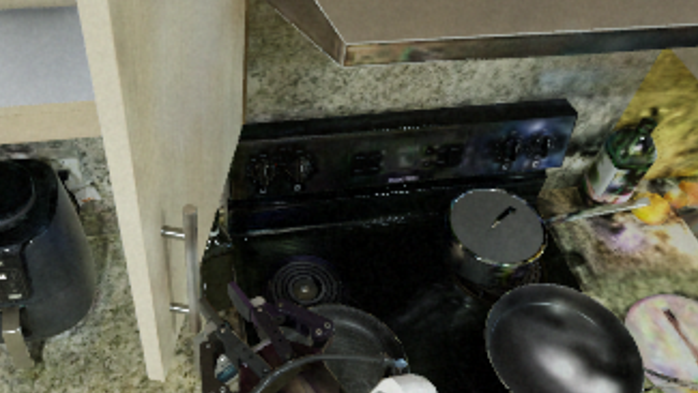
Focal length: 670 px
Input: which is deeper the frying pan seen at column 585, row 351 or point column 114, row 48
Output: frying pan seen at column 585, row 351
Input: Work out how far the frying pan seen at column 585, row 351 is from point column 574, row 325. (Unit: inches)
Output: 2.4
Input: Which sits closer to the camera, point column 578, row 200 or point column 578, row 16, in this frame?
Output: point column 578, row 16
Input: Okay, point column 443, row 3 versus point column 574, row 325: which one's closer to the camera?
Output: point column 443, row 3
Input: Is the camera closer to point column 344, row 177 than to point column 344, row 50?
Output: no
